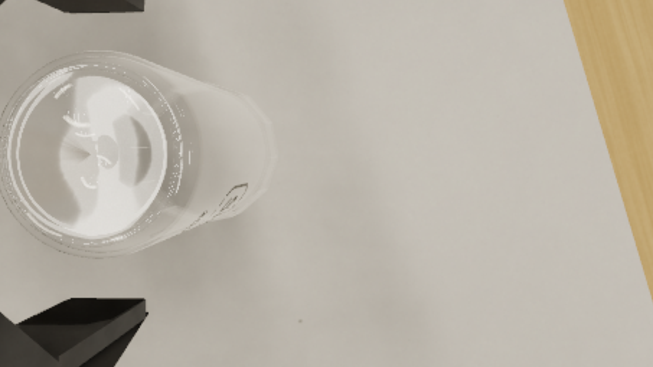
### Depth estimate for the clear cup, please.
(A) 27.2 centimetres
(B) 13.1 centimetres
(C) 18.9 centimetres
(B)

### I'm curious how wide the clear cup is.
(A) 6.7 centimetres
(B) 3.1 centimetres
(A)

